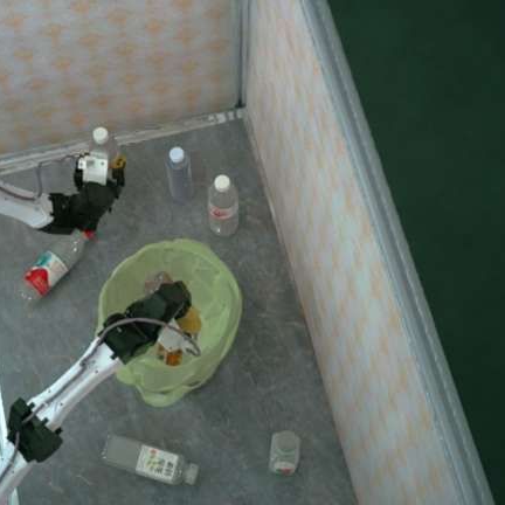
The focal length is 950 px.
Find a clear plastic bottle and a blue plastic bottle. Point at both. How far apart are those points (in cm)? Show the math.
Clear plastic bottle: pixel (129, 449), depth ≈ 199.2 cm
Blue plastic bottle: pixel (184, 192), depth ≈ 220.7 cm
Offset in the image plane ≈ 56.8 cm
Depth offset = 220.7 - 199.2 = 21.5 cm
Total distance = sqrt(offset in the image plane^2 + depth offset^2) = sqrt(56.8^2 + 21.5^2) = 60.7 cm
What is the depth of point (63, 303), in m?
2.190
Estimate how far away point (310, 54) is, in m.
1.498
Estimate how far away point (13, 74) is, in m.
2.115
